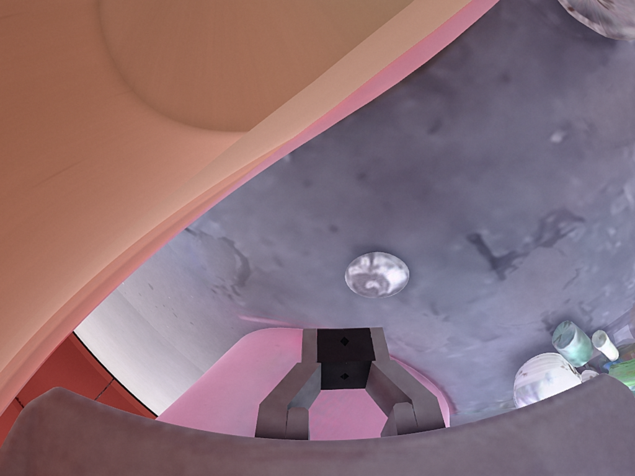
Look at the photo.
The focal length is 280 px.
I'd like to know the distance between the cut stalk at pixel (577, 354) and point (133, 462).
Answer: 7.8 inches
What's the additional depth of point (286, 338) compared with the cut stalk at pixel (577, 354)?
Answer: 3.5 inches
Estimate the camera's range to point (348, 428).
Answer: 5.0 inches
